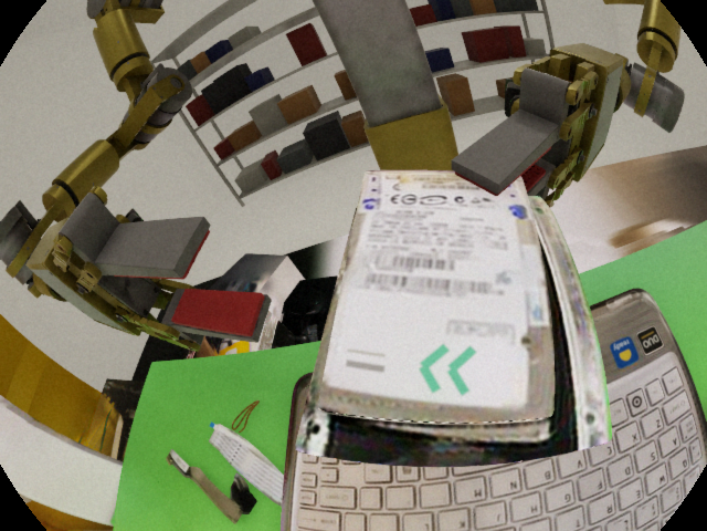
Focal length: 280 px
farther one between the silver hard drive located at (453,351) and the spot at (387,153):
The spot at (387,153)
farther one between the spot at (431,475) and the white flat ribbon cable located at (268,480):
The white flat ribbon cable located at (268,480)
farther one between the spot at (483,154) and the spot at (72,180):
The spot at (72,180)
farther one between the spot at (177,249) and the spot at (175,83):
The spot at (175,83)
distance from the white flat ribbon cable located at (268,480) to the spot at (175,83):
515mm
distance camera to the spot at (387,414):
60mm
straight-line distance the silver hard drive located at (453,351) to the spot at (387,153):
426mm
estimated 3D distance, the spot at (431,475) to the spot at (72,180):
485mm
